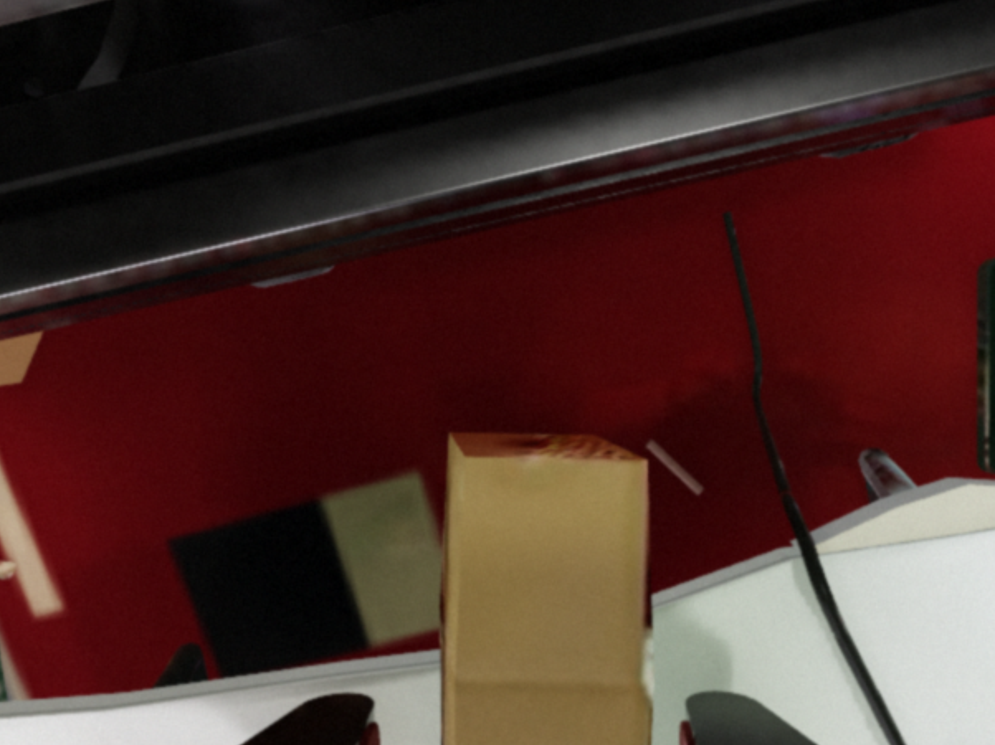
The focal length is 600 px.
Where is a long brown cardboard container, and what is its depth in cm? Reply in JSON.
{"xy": [579, 626], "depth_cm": 17.0}
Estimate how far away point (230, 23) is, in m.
0.168
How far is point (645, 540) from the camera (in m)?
0.167
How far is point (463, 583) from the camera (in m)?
0.169
